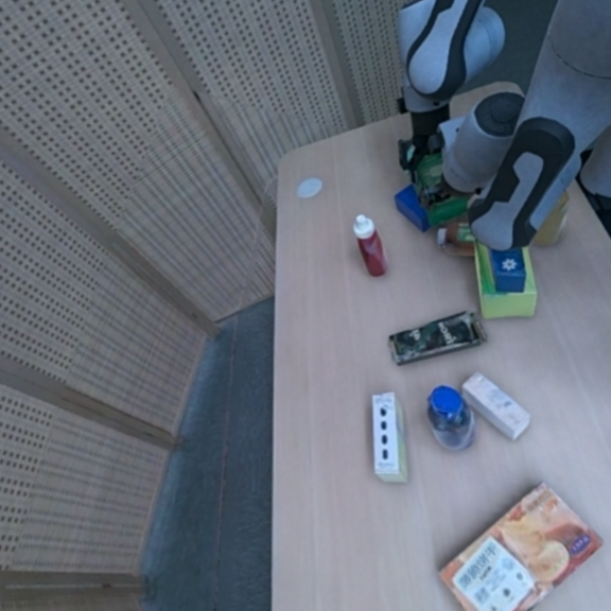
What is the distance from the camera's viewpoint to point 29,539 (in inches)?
43.93

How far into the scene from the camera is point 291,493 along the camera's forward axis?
0.758 metres

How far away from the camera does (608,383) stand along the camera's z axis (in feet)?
2.207

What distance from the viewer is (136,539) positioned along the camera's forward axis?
4.796 feet

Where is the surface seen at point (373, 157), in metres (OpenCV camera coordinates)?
(0.187, -0.405, 1.132)

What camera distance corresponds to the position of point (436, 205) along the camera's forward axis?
87.0cm

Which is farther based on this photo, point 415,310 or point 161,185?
point 161,185

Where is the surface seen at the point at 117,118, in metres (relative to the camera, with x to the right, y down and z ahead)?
(-0.519, -0.517, 1.146)

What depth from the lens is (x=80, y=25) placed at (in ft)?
3.203

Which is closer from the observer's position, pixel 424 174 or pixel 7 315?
pixel 424 174

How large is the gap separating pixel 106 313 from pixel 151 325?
20.6 cm

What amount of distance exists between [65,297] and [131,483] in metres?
0.694

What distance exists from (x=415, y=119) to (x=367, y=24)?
30.97 inches

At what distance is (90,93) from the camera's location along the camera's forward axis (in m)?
1.081

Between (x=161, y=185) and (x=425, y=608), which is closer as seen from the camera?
(x=425, y=608)

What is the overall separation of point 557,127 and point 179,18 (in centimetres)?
102.4

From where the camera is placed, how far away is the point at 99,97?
3.587ft
